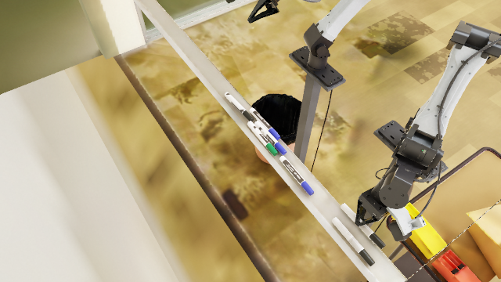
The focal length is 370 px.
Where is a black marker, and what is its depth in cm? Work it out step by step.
Pixel: (345, 233)
Opposite edges: (333, 218), (360, 250)
Span in pixels = √((360 − 333)² + (250 − 218)²) = 42 px
Actual span ≈ 9.8 cm
Depth = focal length × actual span ÷ span in pixels = 370 × 9.8 ÷ 42 = 86.3 cm
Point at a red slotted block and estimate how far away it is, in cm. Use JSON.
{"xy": [449, 262], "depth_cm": 92.5}
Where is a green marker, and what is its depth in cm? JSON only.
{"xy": [261, 138], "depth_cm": 108.6}
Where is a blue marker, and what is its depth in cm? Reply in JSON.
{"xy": [284, 160], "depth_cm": 103.9}
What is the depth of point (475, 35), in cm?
75.2
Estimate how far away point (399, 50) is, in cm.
255.8
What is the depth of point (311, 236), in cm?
176.1
